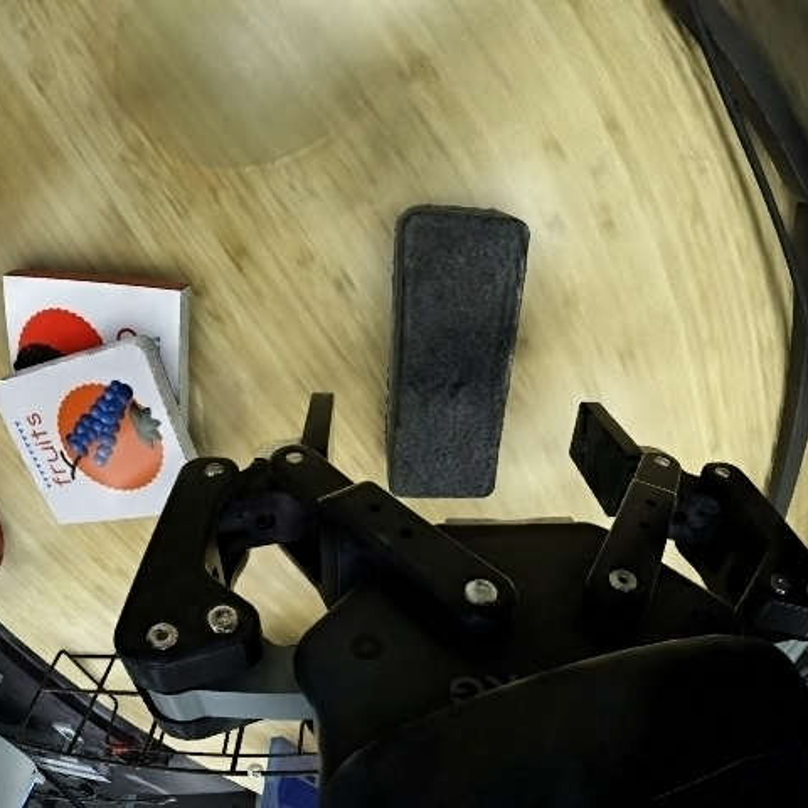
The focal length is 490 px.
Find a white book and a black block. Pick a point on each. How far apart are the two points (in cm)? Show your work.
White book: pixel (105, 423), depth ~ 20.9 cm
Black block: pixel (450, 443), depth ~ 20.8 cm
Difference across the image ~ 15.8 cm
Depth difference = 20.9 - 20.8 = 0.1 cm
Total distance = sqrt(difference across the image**2 + depth difference**2) = sqrt(15.8**2 + 0.1**2) = 15.8 cm
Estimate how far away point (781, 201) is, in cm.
17.9
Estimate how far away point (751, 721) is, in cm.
2.9
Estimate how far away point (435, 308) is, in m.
0.182
